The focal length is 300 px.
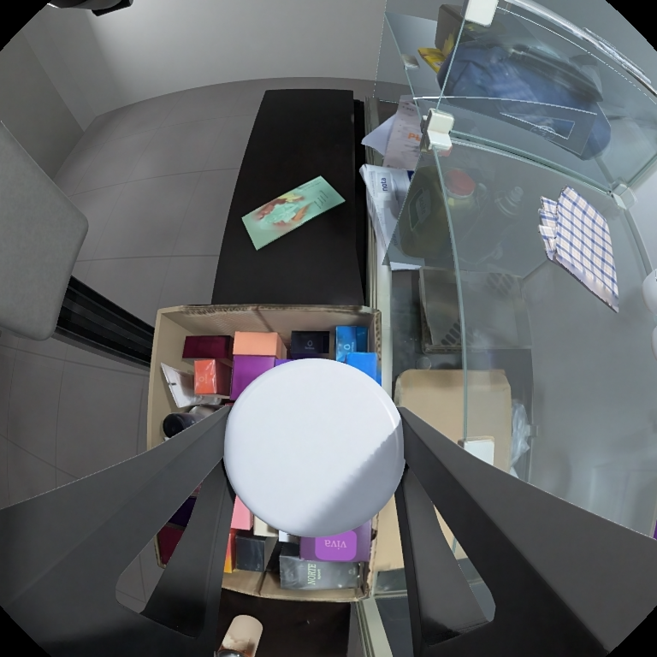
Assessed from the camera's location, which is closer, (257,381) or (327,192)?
(257,381)

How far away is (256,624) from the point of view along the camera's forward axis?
319 mm

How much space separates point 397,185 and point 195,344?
0.506 m

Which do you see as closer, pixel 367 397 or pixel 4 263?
pixel 367 397

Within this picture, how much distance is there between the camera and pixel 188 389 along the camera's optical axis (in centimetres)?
33.2

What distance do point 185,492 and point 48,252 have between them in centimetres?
34.2

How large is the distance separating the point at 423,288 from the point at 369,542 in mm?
389

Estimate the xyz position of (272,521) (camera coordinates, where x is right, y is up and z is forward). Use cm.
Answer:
(-1.3, -4.5, 5.8)

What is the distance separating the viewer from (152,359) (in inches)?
12.42

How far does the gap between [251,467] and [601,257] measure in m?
0.336

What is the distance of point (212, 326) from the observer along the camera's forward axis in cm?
39.4

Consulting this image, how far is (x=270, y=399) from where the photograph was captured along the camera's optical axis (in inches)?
2.74

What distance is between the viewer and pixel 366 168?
56.9cm

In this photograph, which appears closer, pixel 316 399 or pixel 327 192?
pixel 316 399

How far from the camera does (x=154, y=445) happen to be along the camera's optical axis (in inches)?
11.64

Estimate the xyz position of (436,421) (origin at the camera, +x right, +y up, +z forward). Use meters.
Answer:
(0.176, -0.151, 0.444)

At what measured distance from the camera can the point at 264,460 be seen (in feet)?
0.209
